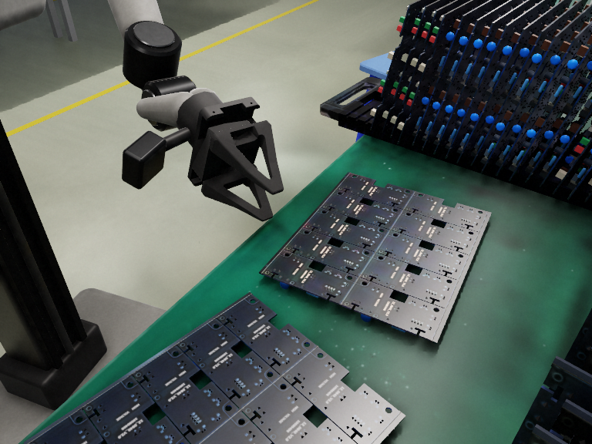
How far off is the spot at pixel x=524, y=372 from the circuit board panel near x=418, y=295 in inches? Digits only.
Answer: 4.0
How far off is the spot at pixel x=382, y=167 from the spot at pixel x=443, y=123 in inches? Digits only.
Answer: 3.9
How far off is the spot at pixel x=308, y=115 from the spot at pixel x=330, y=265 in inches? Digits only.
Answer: 78.0
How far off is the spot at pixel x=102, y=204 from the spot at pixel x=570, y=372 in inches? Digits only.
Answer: 71.6
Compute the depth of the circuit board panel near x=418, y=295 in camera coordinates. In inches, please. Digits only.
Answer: 17.4
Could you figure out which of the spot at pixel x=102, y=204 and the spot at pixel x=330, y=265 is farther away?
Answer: spot at pixel x=102, y=204
